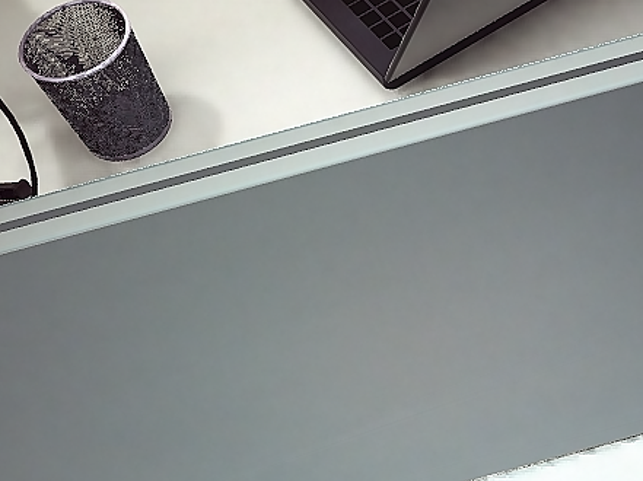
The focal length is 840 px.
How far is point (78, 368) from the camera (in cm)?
30.9
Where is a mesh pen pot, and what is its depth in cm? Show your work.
Location: (129, 112)
Endpoints: (60, 112), (141, 46)
Apparent span = sqrt((141 - 60)^2 + (112 - 46)^2) = 104 px
True span ≈ 8.3 cm
Depth = focal length * true span / apparent span = 840 * 8.3 / 104 = 67.0 cm
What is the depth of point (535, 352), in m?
0.388
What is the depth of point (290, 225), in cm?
26.8
